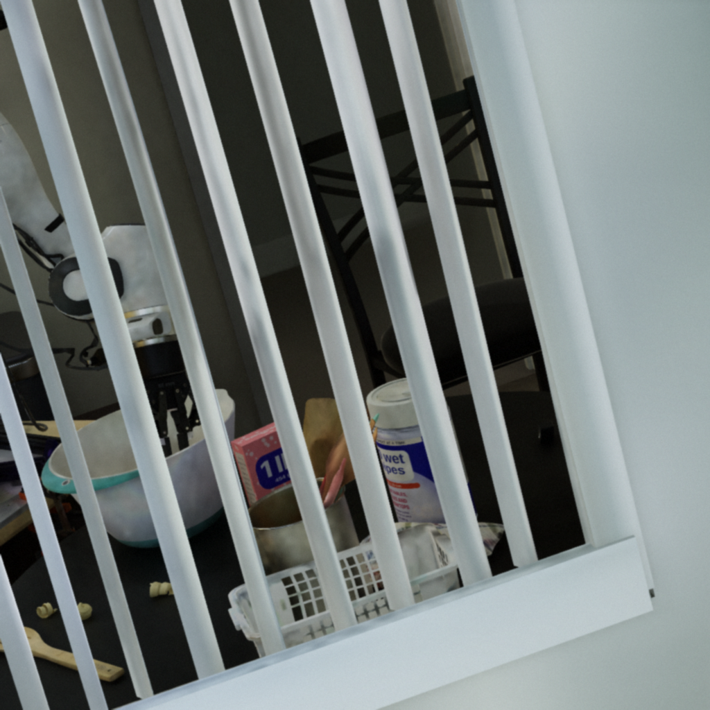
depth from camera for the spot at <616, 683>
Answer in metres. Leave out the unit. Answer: 2.59
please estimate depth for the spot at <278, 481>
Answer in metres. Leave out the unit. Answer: 3.28
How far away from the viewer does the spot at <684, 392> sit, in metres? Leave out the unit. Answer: 2.52
